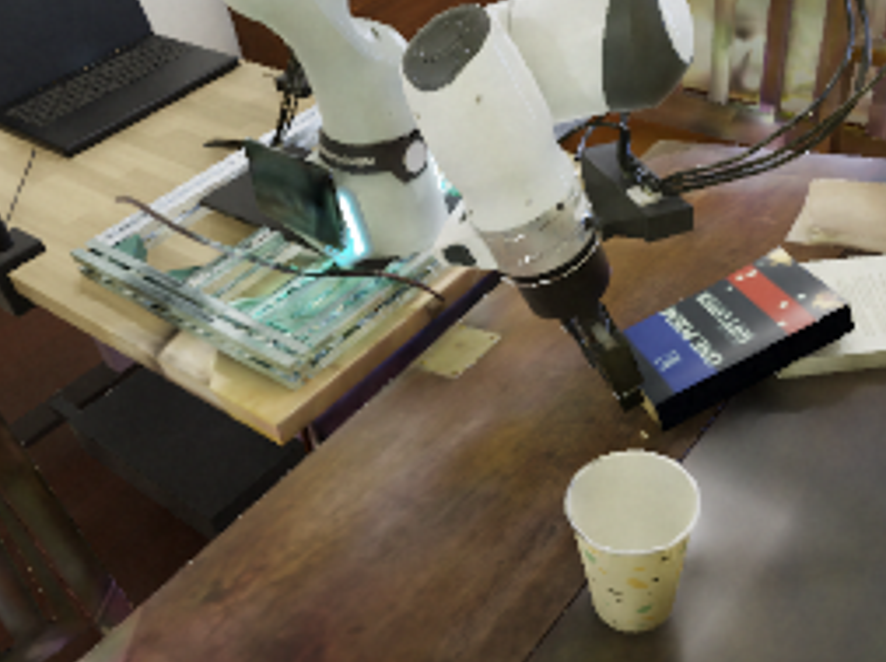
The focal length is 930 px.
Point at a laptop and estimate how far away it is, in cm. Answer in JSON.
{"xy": [43, 5], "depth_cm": 157.6}
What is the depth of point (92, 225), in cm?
129.2
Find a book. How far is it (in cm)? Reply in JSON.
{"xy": [705, 359], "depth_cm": 81.1}
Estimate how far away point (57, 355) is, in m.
2.371
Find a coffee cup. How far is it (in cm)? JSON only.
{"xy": [628, 572], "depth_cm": 60.2}
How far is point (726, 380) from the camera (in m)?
0.802
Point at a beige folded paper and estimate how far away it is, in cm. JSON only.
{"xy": [828, 211], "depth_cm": 99.6}
